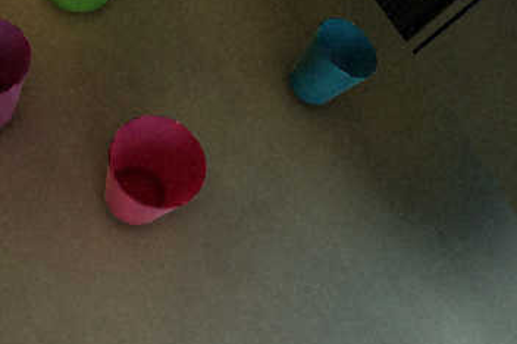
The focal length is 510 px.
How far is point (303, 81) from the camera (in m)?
0.542
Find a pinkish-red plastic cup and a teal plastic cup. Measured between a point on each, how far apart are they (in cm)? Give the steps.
Pinkish-red plastic cup: at (135, 180), depth ≈ 45.0 cm
Teal plastic cup: at (325, 62), depth ≈ 49.6 cm
Offset across the image ≈ 21.5 cm
Depth offset = 49.6 - 45.0 = 4.6 cm
Distance = √(offset across the image² + depth offset²) = √(21.5² + 4.6²) = 22.0 cm
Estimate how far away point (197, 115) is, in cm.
50.5
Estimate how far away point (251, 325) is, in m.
0.447
